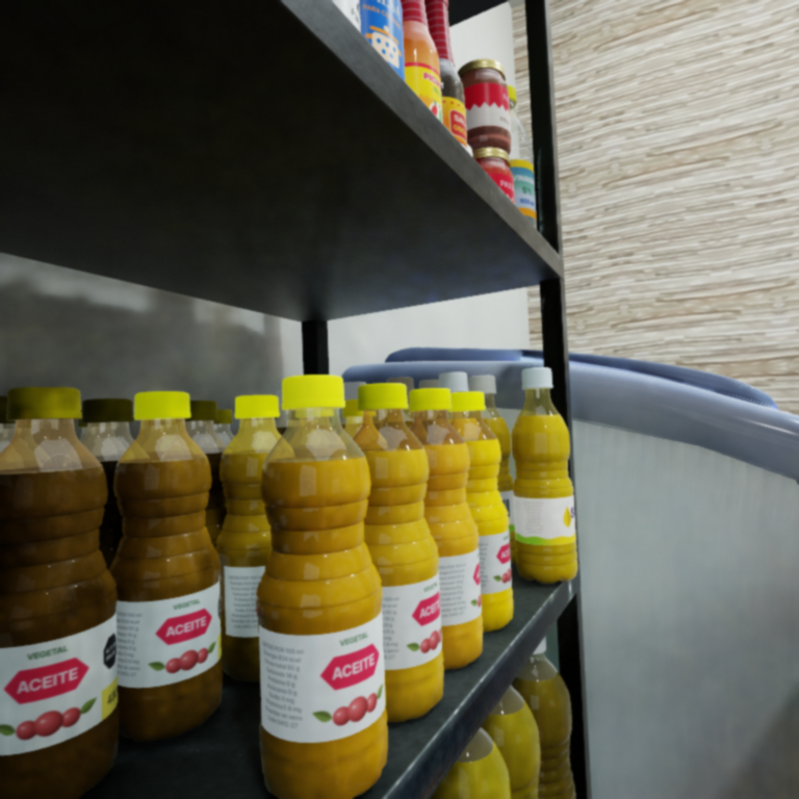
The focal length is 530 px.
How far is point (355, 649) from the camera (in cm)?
24.1
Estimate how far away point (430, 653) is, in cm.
30.9
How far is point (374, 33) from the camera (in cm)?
33.7
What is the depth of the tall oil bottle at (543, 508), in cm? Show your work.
Actual size ≈ 20.2 cm
Edges: (537, 388), (547, 583)
Size in pixels = sqrt((547 - 537)^2 + (583 - 388)^2) = 195 px
Distance from the camera = focal length * actual size / size in pixels = 530 * 20.2 / 195 = 54.9 cm
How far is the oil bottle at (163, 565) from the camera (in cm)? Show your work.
Actual size ≈ 17.8 cm
Edges: (154, 418), (175, 736)
Size in pixels = sqrt((175 - 154)^2 + (736 - 418)^2) = 319 px
Distance from the camera = focal length * actual size / size in pixels = 530 * 17.8 / 319 = 29.6 cm
